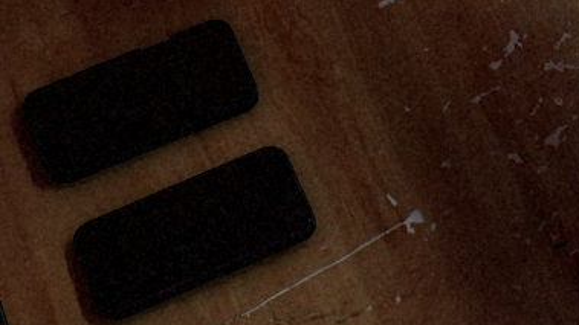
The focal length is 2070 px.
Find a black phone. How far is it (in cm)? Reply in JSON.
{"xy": [203, 78], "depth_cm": 138.1}
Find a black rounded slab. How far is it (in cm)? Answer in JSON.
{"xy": [95, 167], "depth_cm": 136.0}
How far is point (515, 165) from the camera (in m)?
1.341
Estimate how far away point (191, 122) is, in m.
1.367
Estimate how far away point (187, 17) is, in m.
1.417
